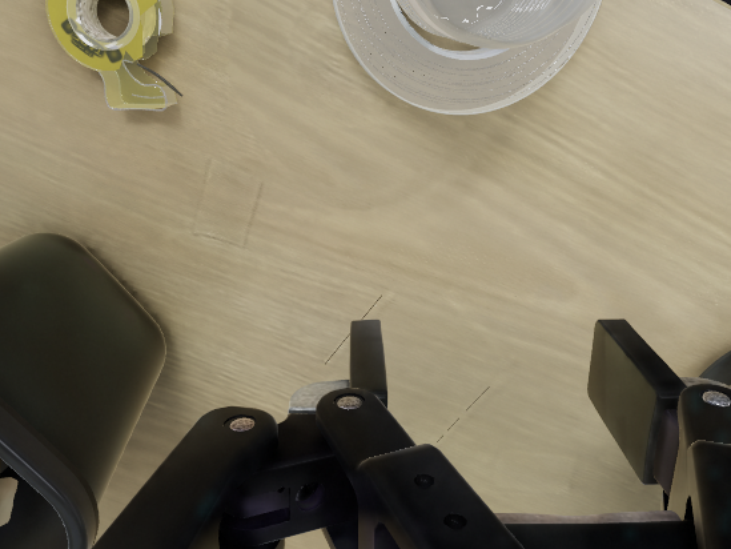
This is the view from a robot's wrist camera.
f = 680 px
Report the depth value at the spot at (706, 219).
0.372 meters

Between the small yellow tape roll located at (135, 85) and the spot at (551, 248), which is at greater depth?
the spot at (551, 248)

Find the depth of the spot at (469, 501).
0.088 meters

How far does the small yellow tape roll located at (135, 85) sit from the spot at (706, 133)?
0.292 meters

From the spot at (7, 531), how far is the spot at (220, 172)?
0.210 meters

The spot at (689, 337) is how far from the spot at (469, 501)?
0.357 meters

If you measured from the camera, would the spot at (7, 531) or the spot at (689, 337) be closer?
the spot at (7, 531)

